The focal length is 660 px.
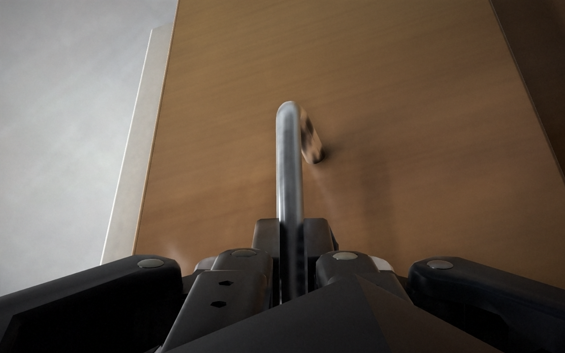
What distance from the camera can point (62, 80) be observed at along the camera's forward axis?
1.711 ft

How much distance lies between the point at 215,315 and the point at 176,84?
8.78 inches

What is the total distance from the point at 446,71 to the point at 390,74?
0.071 feet

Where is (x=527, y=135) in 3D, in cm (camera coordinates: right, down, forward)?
(7.8, -1.3, 20.9)

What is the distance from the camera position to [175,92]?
0.30m

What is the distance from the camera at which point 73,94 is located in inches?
20.94

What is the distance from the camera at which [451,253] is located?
191 millimetres

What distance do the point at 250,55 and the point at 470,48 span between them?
0.10m

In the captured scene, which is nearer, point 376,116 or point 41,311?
point 41,311

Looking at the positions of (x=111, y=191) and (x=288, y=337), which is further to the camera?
(x=111, y=191)

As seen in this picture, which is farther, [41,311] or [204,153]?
[204,153]

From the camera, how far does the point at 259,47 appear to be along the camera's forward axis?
29.8 cm

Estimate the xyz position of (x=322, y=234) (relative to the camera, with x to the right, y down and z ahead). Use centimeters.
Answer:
(1.0, 1.4, 16.1)

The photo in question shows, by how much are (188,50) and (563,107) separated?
0.17m

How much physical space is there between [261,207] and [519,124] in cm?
9.1

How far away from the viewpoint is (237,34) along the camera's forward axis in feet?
1.02

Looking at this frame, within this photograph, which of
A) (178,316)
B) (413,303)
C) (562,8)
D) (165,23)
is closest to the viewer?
(178,316)

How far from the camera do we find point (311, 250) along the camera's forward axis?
149 millimetres

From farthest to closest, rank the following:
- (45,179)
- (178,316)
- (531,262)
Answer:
(45,179), (531,262), (178,316)

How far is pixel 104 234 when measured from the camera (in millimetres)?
661

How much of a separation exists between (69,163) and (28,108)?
6.7 centimetres

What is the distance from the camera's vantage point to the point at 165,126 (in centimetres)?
28.5

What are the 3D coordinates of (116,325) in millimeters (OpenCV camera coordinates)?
(-33, 30, 133)
